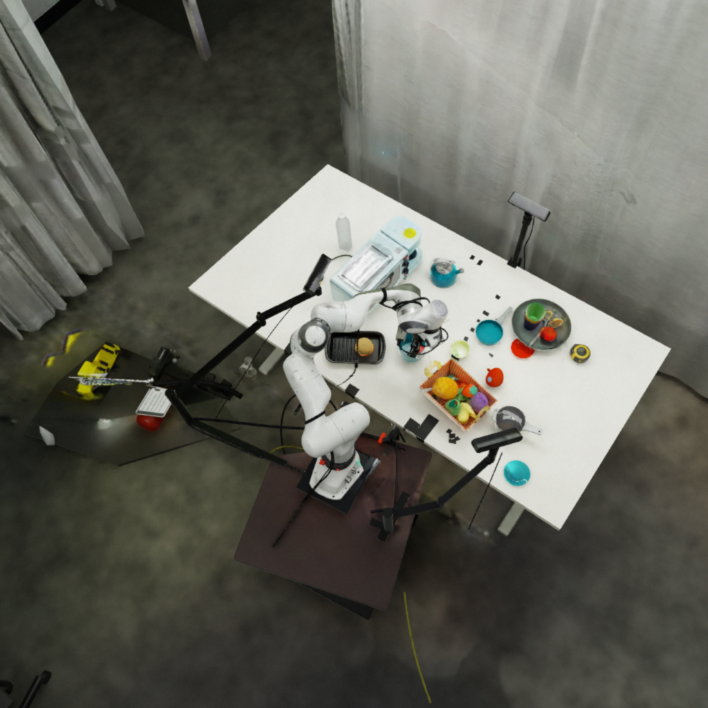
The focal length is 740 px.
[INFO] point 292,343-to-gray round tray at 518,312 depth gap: 0.56 m
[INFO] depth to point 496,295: 3.22 m
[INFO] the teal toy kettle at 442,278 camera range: 3.20 m
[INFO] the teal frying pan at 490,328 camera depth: 3.15 m
